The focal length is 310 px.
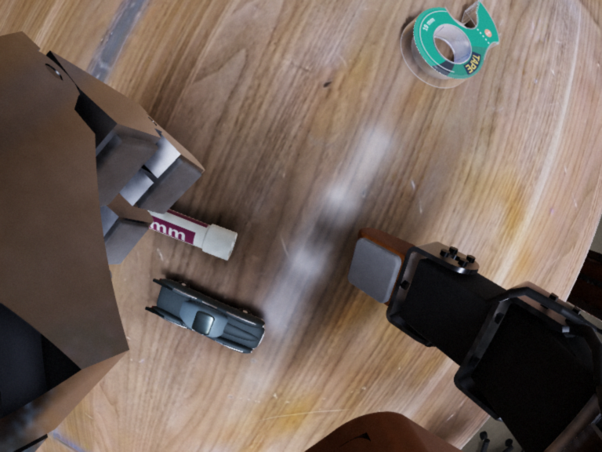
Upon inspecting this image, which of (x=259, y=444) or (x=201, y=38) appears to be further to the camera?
(x=259, y=444)

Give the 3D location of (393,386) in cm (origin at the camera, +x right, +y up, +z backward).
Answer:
(7.8, -13.6, -22.9)

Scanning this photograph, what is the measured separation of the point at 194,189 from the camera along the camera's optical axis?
19.4 centimetres

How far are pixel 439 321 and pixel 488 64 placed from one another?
20.3 cm

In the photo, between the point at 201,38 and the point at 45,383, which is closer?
the point at 45,383

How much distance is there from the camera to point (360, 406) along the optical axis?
231 millimetres

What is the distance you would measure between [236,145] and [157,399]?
0.228 m

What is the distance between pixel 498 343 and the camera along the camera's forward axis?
83mm

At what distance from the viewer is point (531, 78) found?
0.187 m

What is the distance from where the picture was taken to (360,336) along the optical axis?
8.58 inches

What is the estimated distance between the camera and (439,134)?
0.194m

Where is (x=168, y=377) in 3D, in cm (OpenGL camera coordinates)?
(-11.2, -12.7, -22.0)

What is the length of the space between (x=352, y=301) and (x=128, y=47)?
9.81 inches

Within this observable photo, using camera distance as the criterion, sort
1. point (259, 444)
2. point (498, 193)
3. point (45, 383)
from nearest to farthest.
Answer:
point (45, 383), point (498, 193), point (259, 444)

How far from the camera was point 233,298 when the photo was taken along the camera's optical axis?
209 millimetres

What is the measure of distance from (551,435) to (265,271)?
18.4 centimetres

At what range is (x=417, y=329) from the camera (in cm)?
11.3
